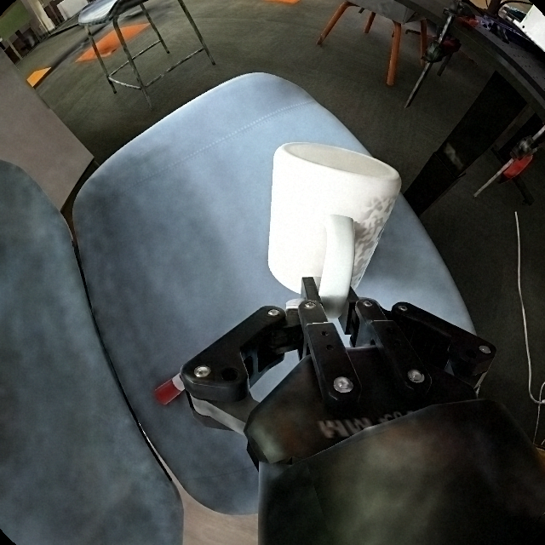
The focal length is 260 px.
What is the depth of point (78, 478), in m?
0.12
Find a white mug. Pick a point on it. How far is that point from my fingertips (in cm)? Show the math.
Where the fingertips would meet: at (322, 290), depth: about 17.0 cm
White mug: at (315, 223), depth: about 16.1 cm
Ahead = object depth - fingertip depth = 16.1 - 17.0 = -0.9 cm
Right of the fingertips: about -0.6 cm
Down from the fingertips: about -4.4 cm
Total distance = sqrt(ahead^2 + right^2 + down^2) = sqrt((-0.9)^2 + (-0.6)^2 + (-4.4)^2) = 4.5 cm
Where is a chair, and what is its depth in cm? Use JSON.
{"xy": [400, 14], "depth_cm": 68.1}
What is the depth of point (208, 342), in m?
0.25
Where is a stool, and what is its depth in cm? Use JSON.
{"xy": [209, 55], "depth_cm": 108.4}
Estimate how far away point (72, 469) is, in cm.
12.6
